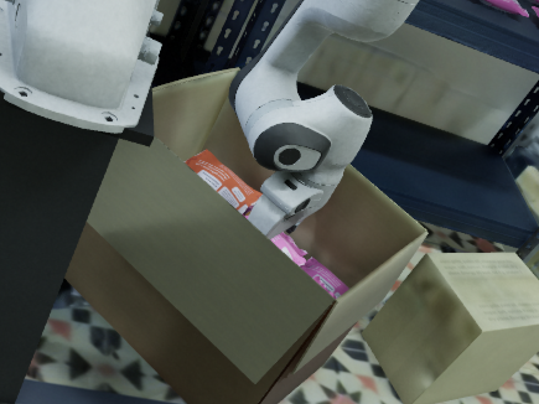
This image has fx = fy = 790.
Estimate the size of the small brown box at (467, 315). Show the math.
Physical size ~ 35.7 cm
Edge pixels: (392, 385), (524, 264)
Size in pixels = sqrt((524 - 392)**2 + (385 - 264)**2) = 179 px
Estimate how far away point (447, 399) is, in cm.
156.5
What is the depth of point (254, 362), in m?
1.053
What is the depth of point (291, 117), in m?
1.097
